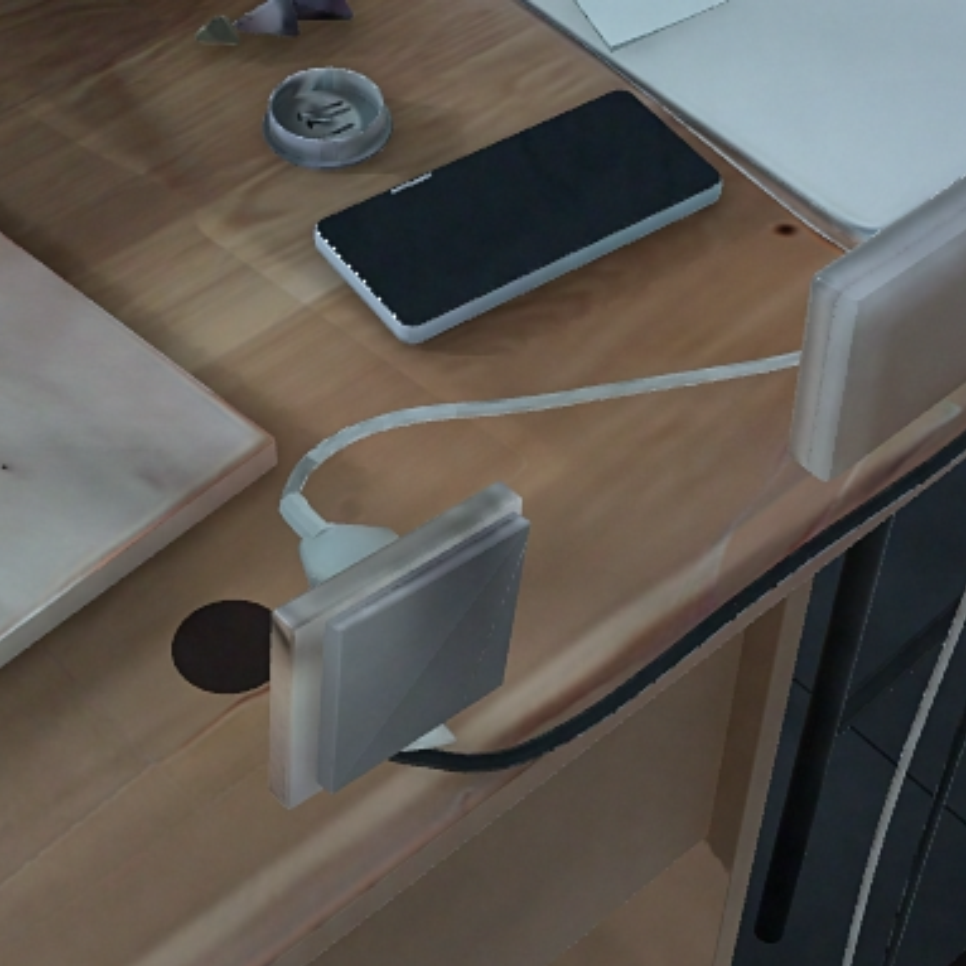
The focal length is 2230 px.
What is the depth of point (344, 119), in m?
1.017
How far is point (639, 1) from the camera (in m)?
1.083
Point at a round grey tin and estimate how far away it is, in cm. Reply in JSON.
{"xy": [372, 127], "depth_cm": 99.8}
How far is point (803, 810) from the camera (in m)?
1.472
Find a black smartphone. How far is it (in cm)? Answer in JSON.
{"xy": [414, 235], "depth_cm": 95.8}
